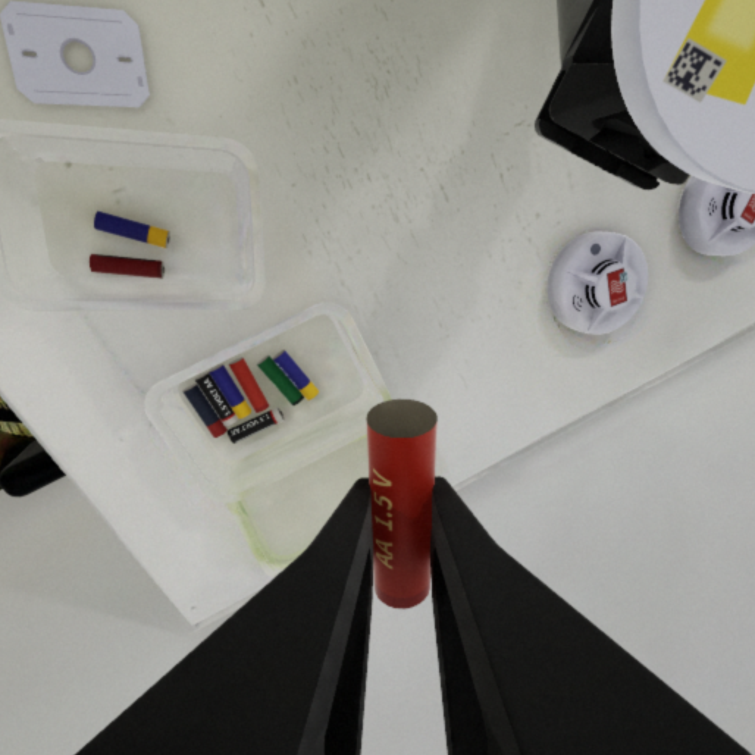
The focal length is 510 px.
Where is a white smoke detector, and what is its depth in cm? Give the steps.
Position in the image: (608, 290)
Opposite edges: (597, 232), (597, 334)
Span in pixels = 334 - 232 = 102 px
Actual span: about 9.5 cm
Depth = focal length * actual span / span in pixels = 510 * 9.5 / 102 = 47.5 cm
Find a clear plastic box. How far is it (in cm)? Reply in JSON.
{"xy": [210, 253], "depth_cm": 41.1}
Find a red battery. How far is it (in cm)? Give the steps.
Position in the image: (407, 498)
Opposite edges: (371, 504), (431, 504)
Span in pixels = 431 - 371 = 60 px
Actual span: about 1.2 cm
Depth = focal length * actual span / span in pixels = 510 * 1.2 / 60 = 10.2 cm
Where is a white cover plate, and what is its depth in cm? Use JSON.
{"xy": [80, 24], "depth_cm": 34.4}
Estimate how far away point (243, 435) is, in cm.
45.1
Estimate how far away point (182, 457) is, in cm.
40.6
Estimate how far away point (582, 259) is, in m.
0.471
